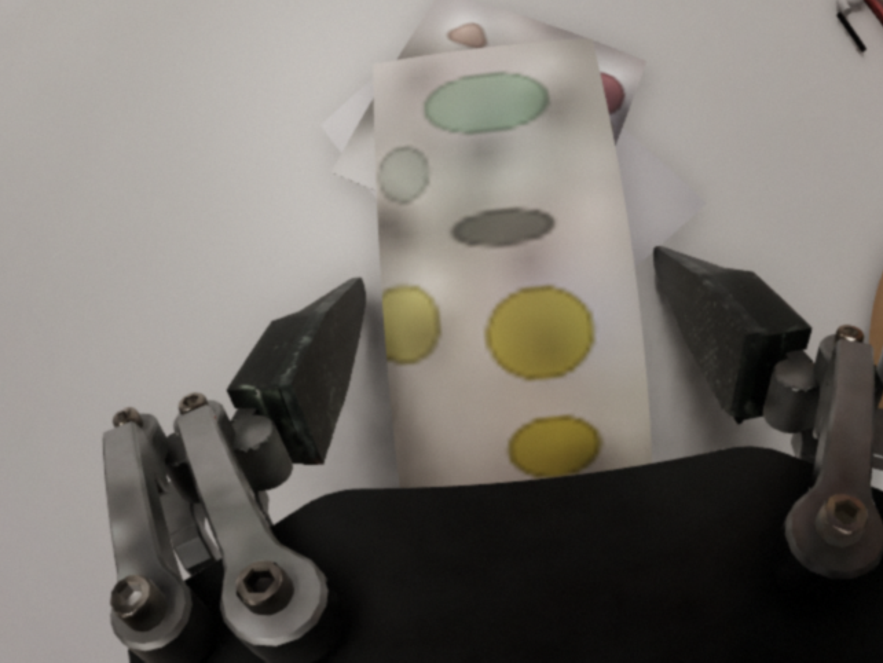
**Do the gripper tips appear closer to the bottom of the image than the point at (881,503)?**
no

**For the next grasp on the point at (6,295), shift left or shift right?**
left

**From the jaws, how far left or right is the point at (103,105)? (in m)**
0.176 m to the left

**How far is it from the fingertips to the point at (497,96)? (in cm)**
approx. 5.1 cm

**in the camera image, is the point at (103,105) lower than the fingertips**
no

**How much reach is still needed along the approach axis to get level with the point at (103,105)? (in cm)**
approx. 5.3 cm

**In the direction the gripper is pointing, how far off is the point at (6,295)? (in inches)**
approx. 0.2 in

